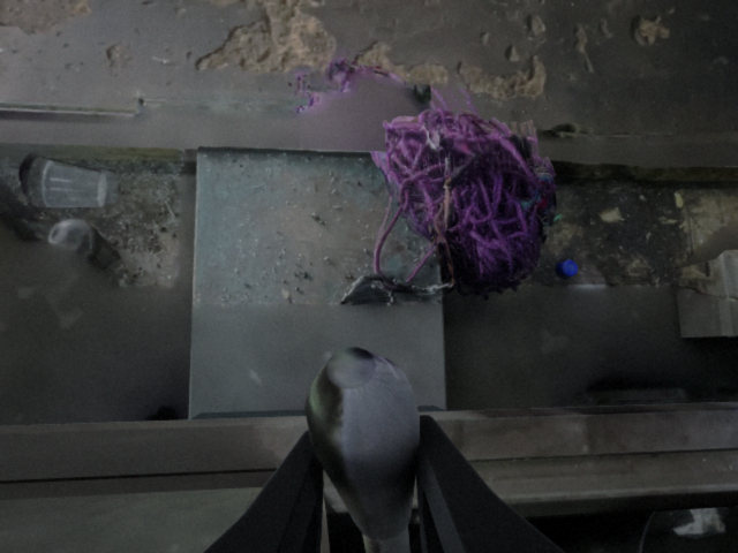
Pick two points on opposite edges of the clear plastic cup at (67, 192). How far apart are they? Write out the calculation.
Actual span ≈ 6.1 cm
Edge pixels: (67, 165), (67, 207)
Span in pixels = 207 − 165 = 42 px
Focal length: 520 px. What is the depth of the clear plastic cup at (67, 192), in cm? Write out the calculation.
Depth = focal length × actual span / span in pixels = 520 × 6.1 / 42 = 75.5 cm
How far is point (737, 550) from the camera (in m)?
0.858
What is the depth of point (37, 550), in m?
0.241
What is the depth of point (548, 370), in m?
0.861
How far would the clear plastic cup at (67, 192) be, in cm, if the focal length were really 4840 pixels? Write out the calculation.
Depth = focal length × actual span / span in pixels = 4840 × 6.1 / 42 = 703.0 cm
